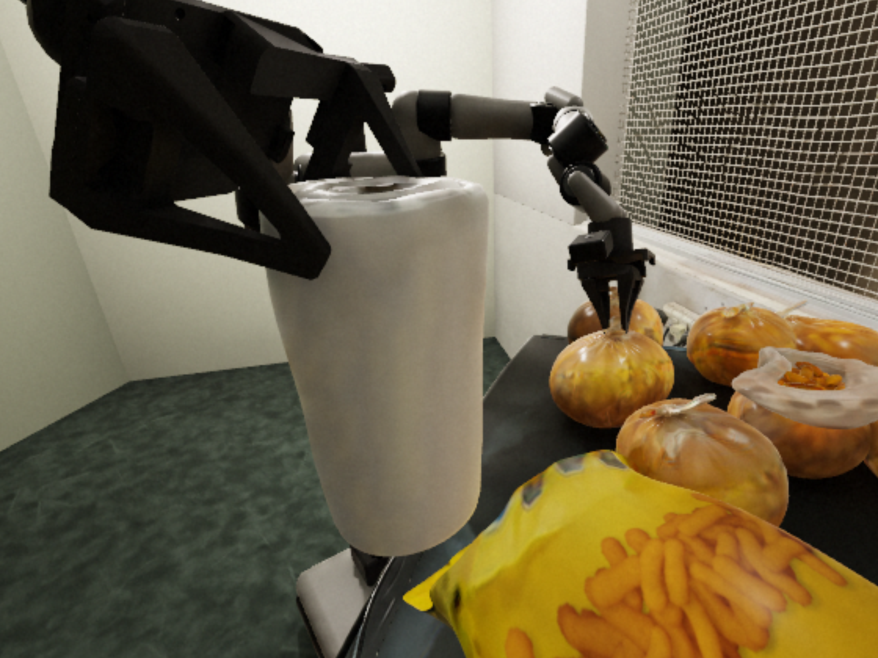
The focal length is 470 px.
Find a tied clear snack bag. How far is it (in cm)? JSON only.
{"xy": [616, 384], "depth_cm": 55.1}
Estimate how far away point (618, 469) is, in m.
0.36
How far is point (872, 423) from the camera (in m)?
0.50
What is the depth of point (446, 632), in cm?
36.2
